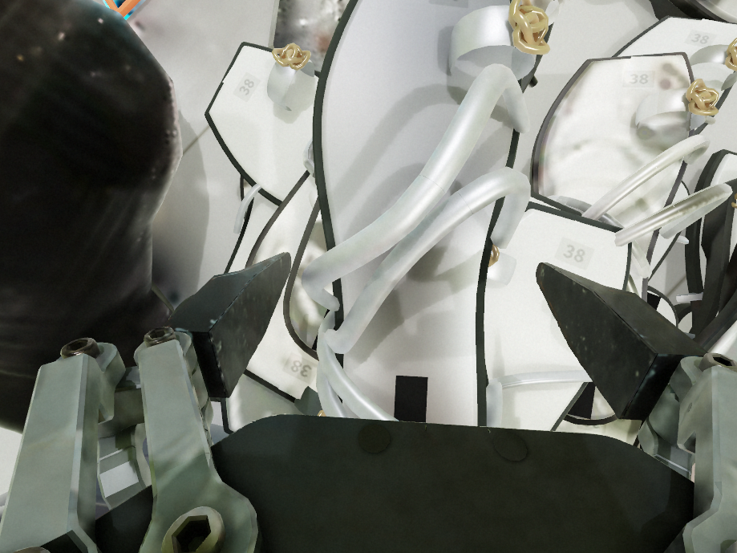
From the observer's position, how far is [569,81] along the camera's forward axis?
23.7 cm

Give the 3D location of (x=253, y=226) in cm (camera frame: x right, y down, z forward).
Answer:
(-8.3, -3.6, 24.6)

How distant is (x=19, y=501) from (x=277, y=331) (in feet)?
0.51

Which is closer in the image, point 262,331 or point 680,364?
point 680,364

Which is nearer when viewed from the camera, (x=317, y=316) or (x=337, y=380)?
(x=337, y=380)

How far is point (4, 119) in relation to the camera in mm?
174

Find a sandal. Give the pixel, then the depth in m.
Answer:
[645, 123], 0.217 m

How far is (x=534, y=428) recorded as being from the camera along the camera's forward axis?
168mm

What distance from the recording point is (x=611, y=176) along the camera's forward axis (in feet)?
0.72

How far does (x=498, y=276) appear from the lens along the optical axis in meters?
0.16

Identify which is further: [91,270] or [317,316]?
[91,270]

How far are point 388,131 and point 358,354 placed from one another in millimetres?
90

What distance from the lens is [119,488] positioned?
62mm

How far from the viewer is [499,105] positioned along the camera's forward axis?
13.6cm

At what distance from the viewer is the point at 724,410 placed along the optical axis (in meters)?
0.04

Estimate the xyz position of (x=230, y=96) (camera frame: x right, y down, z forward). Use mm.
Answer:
(-94, -123, 232)

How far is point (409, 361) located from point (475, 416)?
33 millimetres

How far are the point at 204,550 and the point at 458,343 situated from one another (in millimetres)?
110
